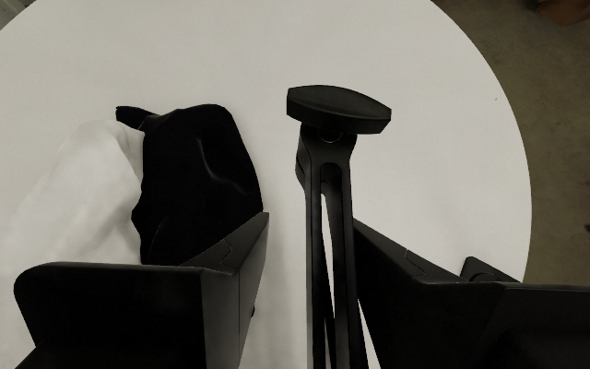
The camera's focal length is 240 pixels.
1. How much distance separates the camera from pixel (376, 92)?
It's 15.8 inches away.
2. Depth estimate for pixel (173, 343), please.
Maybe 1.6 inches.
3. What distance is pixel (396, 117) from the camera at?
Depth: 15.4 inches.
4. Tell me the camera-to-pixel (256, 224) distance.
I'd estimate 3.6 inches.
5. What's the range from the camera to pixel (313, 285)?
3.4 inches or so.
